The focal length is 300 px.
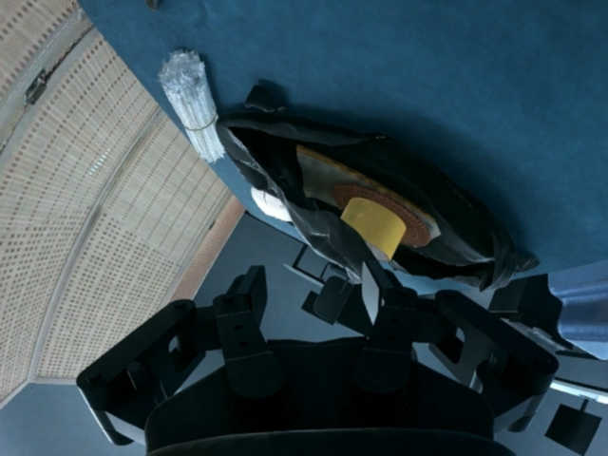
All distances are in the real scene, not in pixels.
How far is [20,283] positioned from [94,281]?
0.346 m

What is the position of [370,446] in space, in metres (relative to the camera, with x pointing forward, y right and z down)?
(0.023, 0.007, 0.022)

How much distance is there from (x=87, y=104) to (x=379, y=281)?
0.586 m

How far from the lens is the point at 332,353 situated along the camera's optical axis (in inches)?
3.07

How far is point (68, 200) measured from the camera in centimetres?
53.7

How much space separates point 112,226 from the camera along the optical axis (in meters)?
0.783

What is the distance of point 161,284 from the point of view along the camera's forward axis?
1055 millimetres

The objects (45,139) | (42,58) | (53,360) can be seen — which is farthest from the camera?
(53,360)

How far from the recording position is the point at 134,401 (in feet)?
0.207

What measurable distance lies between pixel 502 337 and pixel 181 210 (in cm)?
106.2

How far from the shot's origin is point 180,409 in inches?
2.20

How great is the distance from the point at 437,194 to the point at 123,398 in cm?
28.9

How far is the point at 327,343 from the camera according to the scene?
0.085 metres

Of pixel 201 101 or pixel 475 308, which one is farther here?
pixel 201 101

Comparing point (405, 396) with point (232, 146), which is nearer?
point (405, 396)

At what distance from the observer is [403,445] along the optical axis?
2.3 centimetres

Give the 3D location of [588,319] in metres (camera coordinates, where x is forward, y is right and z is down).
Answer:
(0.329, 0.495, 0.159)
